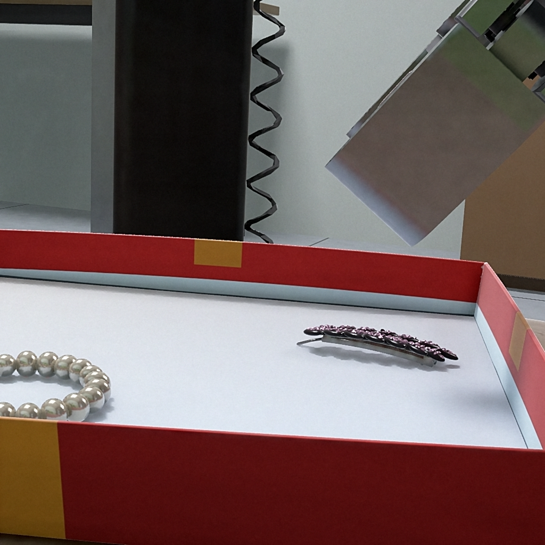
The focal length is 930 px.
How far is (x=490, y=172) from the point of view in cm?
24.3

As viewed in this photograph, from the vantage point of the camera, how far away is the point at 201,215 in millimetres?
967

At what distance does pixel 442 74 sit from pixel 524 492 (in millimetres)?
105

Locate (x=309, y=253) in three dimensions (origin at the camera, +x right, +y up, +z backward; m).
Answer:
(0.019, 0.010, -0.481)

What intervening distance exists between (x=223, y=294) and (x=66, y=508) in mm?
260

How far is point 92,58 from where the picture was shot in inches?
39.93

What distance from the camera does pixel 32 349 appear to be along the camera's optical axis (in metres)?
0.383

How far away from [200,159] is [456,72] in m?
0.730

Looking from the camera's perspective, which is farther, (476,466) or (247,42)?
(247,42)

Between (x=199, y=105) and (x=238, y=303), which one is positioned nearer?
(x=238, y=303)

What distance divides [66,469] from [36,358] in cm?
12.5

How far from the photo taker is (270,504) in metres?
0.227

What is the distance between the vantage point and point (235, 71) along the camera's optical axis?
0.948 meters

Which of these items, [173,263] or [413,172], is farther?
[173,263]

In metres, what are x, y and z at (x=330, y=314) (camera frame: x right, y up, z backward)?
(0.029, -0.021, -0.463)

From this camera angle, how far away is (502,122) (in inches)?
9.37

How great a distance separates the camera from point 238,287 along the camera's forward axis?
488 mm

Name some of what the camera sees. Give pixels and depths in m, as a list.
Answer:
- white pearl bracelet [88,402]: 0.305 m
- dark purple rhinestone barrette [419,353]: 0.377 m
